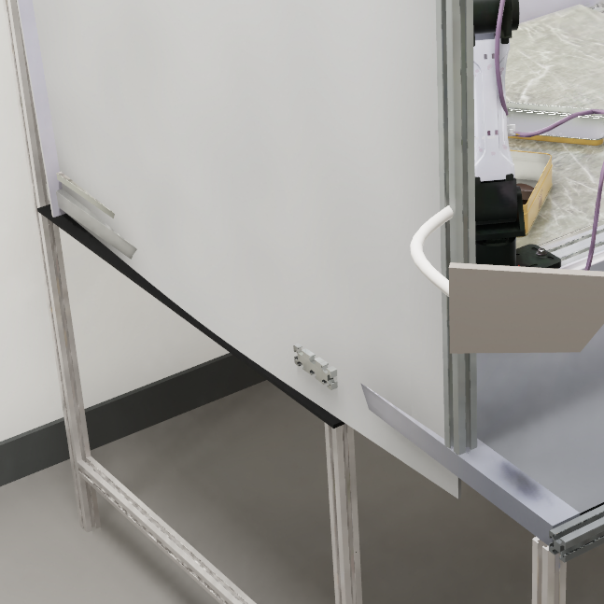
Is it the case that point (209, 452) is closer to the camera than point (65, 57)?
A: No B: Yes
A
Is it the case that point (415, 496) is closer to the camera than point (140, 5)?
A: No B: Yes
A
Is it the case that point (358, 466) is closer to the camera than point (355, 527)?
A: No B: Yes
A
